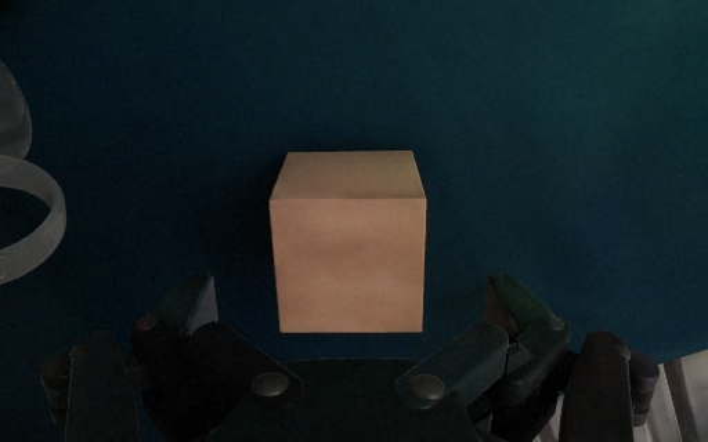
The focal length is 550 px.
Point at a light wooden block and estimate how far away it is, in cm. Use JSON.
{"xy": [343, 271], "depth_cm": 21.6}
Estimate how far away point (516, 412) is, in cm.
14.5
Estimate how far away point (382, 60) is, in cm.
24.3
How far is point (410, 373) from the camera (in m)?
0.12
